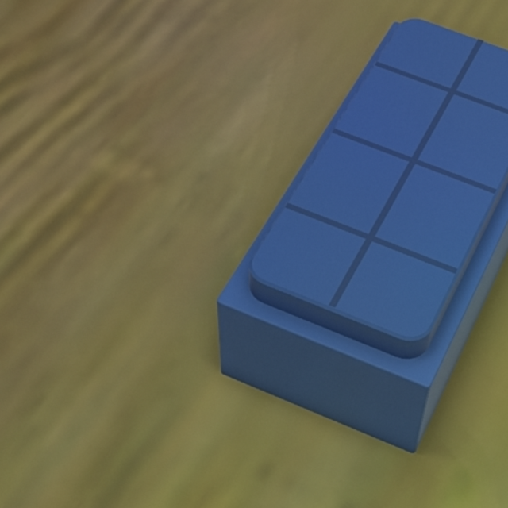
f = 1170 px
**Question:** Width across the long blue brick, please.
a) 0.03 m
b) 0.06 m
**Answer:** a

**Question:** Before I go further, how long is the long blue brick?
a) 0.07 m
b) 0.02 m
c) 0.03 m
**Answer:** a

